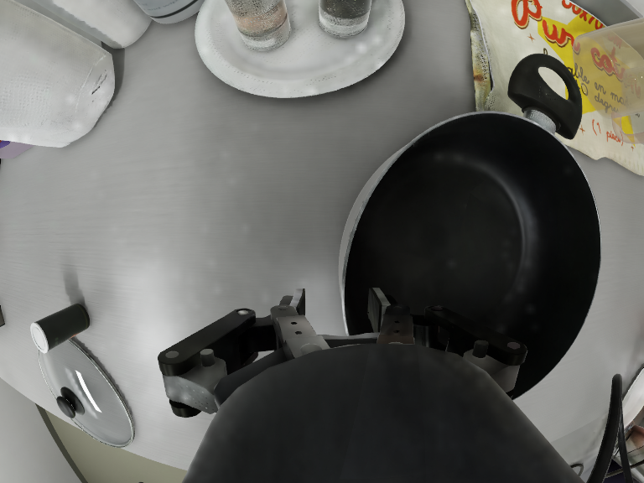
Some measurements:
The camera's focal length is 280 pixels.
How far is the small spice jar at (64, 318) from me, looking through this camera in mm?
The depth is 243 mm.
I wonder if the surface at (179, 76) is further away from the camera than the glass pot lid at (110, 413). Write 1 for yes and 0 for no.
0
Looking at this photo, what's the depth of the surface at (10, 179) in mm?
It's 264 mm away.
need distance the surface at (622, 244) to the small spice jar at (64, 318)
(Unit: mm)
That's roughly 819 mm.
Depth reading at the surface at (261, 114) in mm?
The surface at (261, 114) sits about 253 mm away.
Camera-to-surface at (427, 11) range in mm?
About 231 mm.
